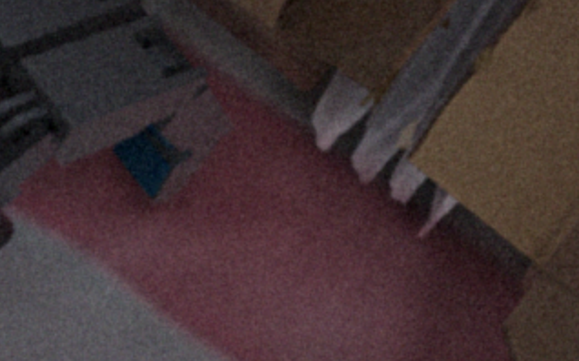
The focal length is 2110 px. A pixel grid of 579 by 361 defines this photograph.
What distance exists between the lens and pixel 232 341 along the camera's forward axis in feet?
2.47

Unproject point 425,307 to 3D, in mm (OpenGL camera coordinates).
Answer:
(48, -45, -750)

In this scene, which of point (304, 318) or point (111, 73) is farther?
point (304, 318)

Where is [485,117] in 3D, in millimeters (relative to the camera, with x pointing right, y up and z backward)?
(55, 18, -590)

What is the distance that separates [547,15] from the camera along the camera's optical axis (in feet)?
1.93

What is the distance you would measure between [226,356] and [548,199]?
0.19m

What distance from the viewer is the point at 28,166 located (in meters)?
0.61

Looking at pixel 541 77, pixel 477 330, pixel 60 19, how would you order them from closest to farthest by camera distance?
pixel 541 77, pixel 60 19, pixel 477 330

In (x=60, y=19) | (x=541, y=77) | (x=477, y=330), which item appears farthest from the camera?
(x=477, y=330)

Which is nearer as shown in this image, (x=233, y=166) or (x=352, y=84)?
(x=352, y=84)

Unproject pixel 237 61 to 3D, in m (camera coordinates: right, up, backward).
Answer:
(-0.019, 0.043, -0.762)

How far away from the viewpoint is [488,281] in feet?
2.46

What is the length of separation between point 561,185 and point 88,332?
22.2 centimetres

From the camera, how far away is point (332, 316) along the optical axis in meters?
0.75

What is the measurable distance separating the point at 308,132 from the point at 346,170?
0.02 metres

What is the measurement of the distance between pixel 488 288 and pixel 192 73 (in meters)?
0.16

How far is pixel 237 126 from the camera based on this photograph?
760mm

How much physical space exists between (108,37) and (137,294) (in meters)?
0.14

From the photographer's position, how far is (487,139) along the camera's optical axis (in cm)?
59.1

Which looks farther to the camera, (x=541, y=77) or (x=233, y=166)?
(x=233, y=166)

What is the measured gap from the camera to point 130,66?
0.64 meters

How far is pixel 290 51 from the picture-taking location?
0.66 metres

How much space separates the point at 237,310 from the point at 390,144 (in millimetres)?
95
